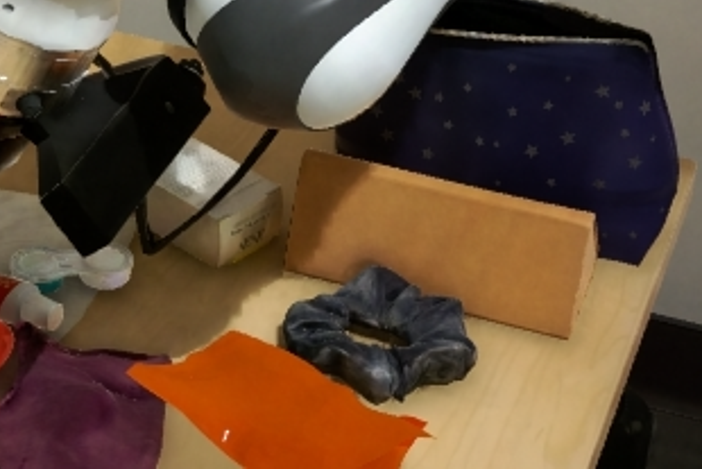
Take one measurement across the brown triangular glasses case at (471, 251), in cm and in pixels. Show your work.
True size: about 16.5 cm
Edge pixels: (292, 210), (590, 279)
Size in the image = sqrt((590 - 292)^2 + (279 - 210)^2) = 306 px
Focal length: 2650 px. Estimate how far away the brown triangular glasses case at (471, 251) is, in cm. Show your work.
Distance from the camera = focal length * true size / size in the image = 2650 * 16.5 / 306 = 142.9 cm
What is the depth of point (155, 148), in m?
1.293
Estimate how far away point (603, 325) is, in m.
1.426
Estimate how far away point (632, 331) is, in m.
1.421
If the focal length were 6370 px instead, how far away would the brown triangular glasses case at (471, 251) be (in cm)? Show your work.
Distance from the camera = focal length * true size / size in the image = 6370 * 16.5 / 306 = 343.5 cm
